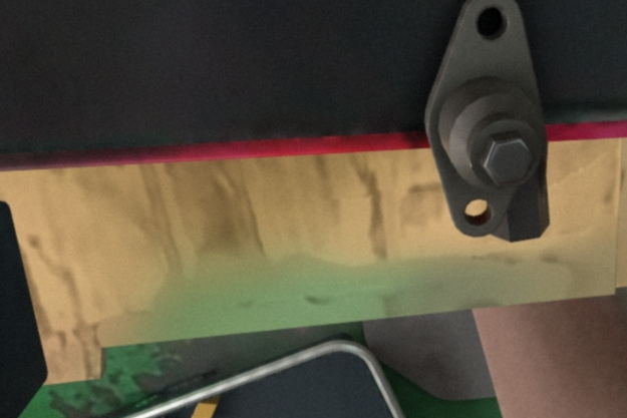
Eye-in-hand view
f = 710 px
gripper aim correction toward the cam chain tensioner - 16 millimeters right, 11 millimeters up
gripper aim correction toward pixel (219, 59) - 30 millimeters left, 16 millimeters up
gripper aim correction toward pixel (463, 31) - 14 millimeters right, 21 millimeters up
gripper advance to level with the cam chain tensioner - 43 millimeters
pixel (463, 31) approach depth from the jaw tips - 58 millimeters
